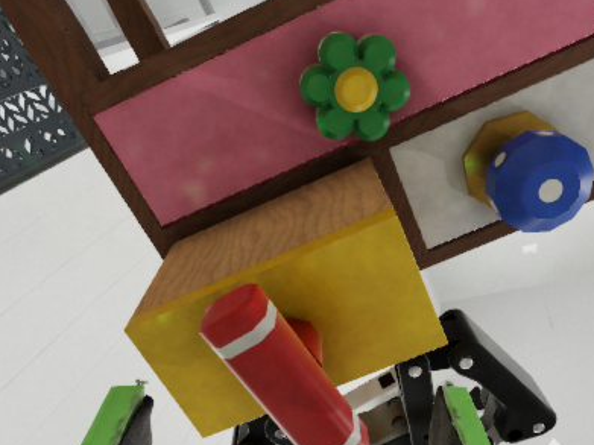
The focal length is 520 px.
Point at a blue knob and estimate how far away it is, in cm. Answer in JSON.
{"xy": [532, 201], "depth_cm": 19.6}
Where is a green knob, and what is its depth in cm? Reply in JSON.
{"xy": [348, 99], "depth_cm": 18.1}
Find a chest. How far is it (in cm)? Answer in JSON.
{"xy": [50, 49], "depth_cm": 19.8}
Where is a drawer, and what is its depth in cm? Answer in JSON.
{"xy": [445, 196], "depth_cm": 23.5}
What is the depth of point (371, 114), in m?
0.185
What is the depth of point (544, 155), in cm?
19.0
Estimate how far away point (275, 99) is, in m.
0.212
